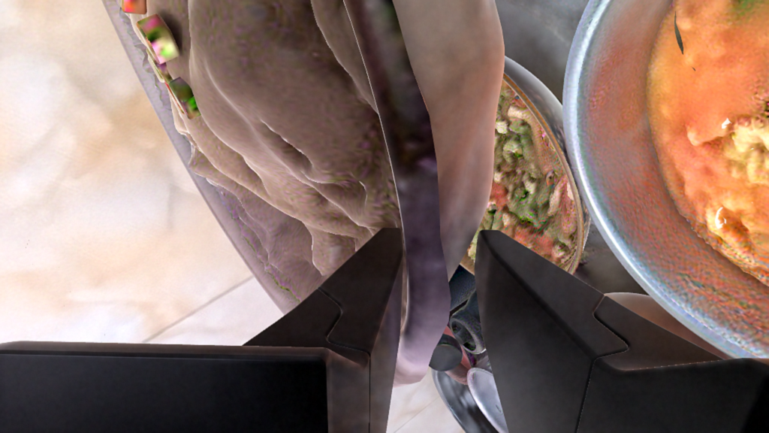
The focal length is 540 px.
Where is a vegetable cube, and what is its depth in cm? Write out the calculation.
Pixel: (183, 98)
Opposite edges: (175, 79), (195, 117)
Size in the image = sqrt((195 - 175)^2 + (117 - 79)^2) = 43 px
Real size ≈ 1.0 cm
Distance = focal length * real size / size in the image = 540 * 1.0 / 43 = 12.6 cm
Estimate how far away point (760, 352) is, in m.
0.272
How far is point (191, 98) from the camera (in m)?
0.133
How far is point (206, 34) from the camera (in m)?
0.112
